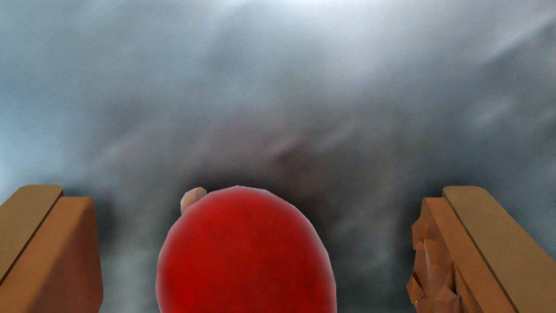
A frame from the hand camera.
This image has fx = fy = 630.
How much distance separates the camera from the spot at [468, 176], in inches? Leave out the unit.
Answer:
3
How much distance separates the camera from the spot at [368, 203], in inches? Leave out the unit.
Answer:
3
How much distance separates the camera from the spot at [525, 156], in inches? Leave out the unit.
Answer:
3
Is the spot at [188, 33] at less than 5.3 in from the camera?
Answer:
Yes
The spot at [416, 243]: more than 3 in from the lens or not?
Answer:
No
